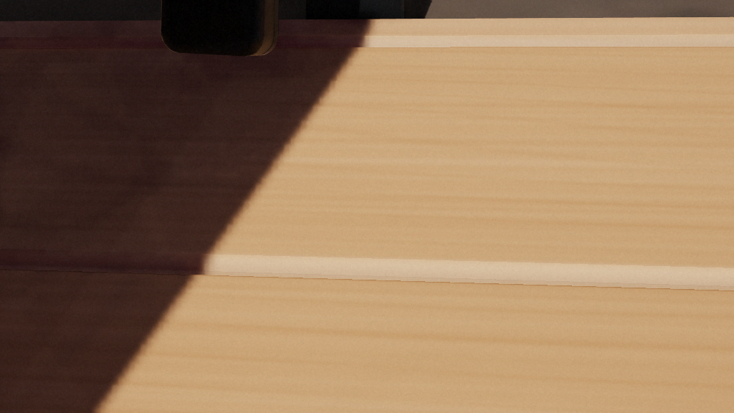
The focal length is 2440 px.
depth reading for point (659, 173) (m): 0.43
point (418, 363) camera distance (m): 0.38
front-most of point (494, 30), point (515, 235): point (515, 235)
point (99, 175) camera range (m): 0.46
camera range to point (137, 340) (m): 0.40
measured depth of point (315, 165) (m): 0.45
